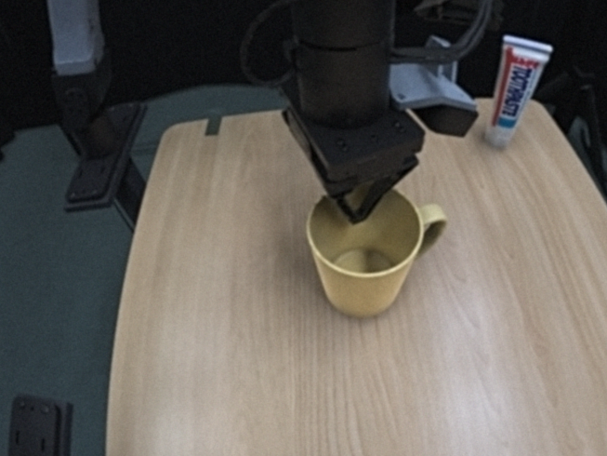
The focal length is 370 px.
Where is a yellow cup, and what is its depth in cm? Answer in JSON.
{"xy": [383, 249], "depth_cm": 35.9}
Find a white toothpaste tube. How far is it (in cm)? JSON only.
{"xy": [519, 65], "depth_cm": 37.3}
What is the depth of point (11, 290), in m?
0.979
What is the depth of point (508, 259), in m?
0.368
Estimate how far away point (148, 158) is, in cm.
132.9
